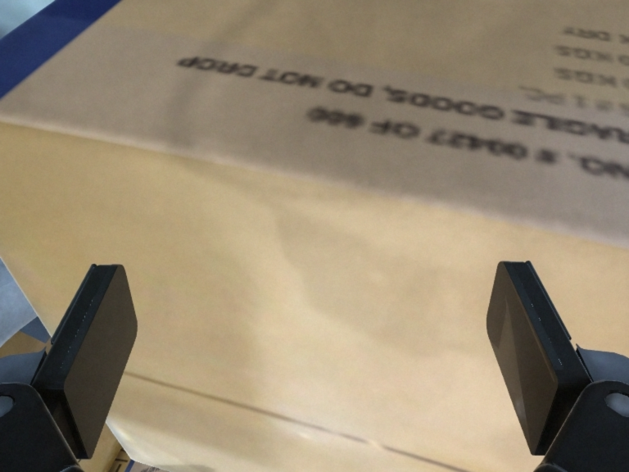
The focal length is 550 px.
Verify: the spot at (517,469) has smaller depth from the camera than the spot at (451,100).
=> No.
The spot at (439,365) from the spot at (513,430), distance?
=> 0.050 m.
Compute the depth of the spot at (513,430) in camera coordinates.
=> 0.233 m.
